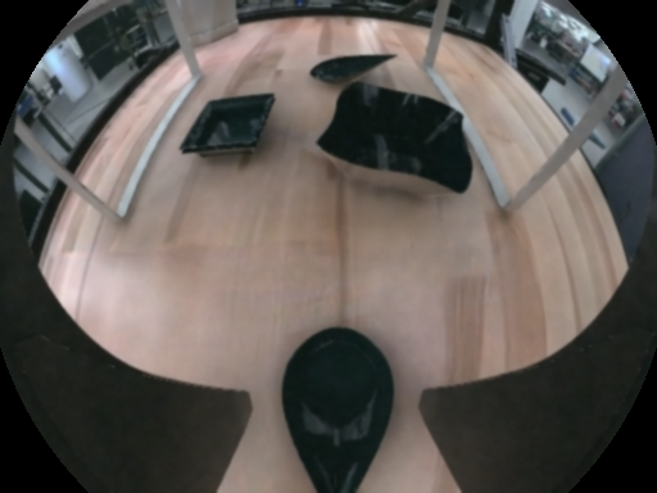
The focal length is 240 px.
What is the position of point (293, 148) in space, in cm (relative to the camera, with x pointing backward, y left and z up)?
(-16.1, 2.6, 7.1)

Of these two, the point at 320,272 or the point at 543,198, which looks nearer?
the point at 320,272

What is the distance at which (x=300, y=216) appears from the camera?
0.138m

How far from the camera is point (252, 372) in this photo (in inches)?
4.09

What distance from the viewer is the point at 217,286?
12.1 cm

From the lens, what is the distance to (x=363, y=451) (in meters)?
0.078

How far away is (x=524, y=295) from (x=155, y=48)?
0.643m

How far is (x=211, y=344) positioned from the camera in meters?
0.109

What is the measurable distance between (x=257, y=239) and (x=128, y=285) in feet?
0.331

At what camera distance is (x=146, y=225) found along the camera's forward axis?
13.8cm

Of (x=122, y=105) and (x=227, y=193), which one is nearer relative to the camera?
(x=227, y=193)

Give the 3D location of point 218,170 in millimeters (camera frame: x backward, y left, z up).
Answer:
(-154, 80, 56)

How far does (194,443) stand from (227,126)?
0.651 ft

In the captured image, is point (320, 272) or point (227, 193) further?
point (227, 193)

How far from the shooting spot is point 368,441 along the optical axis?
0.081 metres

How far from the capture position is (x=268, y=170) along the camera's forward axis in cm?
15.3

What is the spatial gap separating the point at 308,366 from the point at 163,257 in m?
0.113
